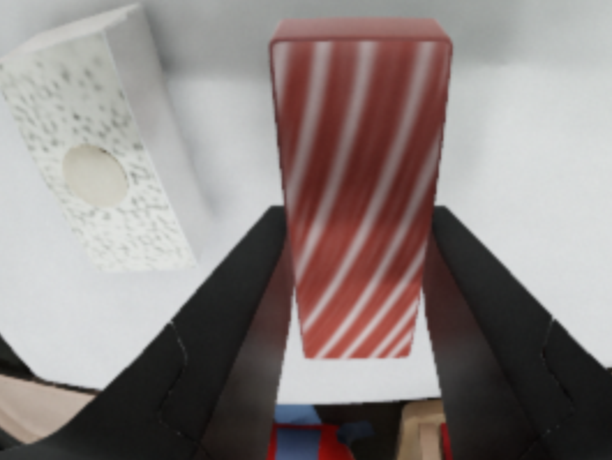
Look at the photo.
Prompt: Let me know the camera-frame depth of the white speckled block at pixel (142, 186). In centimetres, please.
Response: That's 11.0 centimetres.

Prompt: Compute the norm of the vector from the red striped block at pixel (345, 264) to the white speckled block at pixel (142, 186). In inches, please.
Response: It's about 2.3 inches.

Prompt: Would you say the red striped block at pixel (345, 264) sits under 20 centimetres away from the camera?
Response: yes

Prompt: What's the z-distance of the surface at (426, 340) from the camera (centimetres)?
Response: 18.5 centimetres from the camera.

